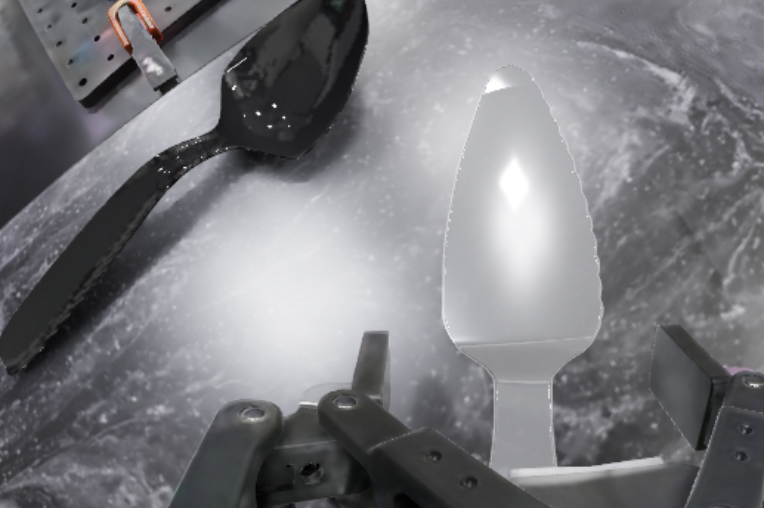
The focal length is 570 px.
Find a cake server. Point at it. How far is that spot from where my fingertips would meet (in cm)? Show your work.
Where the fingertips would meet: pixel (520, 344), depth ≈ 16.8 cm
Cake server: pixel (538, 325), depth ≈ 19.5 cm
Ahead = object depth − fingertip depth = 19.5 − 16.8 = 2.7 cm
Right of the fingertips ≈ 1.1 cm
Down from the fingertips ≈ 0.1 cm
Total distance = √(ahead² + right² + down²) = √(2.7² + 1.1² + 0.1²) = 2.9 cm
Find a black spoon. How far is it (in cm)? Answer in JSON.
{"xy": [303, 46], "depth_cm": 23.3}
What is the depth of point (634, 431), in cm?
19.0
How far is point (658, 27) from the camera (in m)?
0.252
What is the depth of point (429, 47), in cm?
24.9
